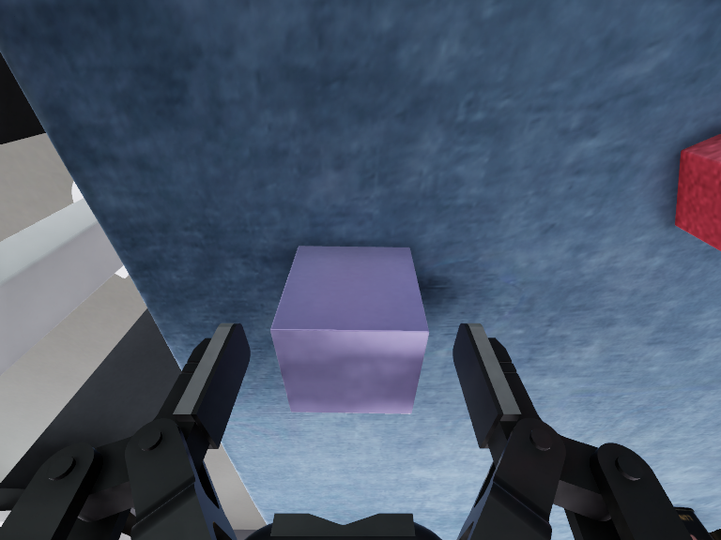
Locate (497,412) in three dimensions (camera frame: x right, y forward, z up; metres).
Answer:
(0.039, 0.084, -0.041)

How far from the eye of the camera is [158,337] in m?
0.52

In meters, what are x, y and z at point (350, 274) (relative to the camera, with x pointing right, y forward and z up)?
(-0.004, 0.116, -0.002)

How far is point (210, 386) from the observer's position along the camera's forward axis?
92 mm

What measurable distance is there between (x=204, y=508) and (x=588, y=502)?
0.09m

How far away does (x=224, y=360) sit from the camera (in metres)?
0.10

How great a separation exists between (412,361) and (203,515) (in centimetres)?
6.7

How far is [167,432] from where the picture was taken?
7.9 cm

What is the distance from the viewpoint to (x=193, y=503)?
0.204 ft

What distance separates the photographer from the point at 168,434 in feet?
0.26

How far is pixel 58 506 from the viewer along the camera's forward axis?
2.60 inches

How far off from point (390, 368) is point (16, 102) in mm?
313

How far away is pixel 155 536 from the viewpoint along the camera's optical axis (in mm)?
58

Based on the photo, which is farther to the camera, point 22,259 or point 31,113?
point 22,259

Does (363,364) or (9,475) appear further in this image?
(9,475)

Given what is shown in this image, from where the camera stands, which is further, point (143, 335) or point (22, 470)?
point (143, 335)

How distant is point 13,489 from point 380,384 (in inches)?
19.09
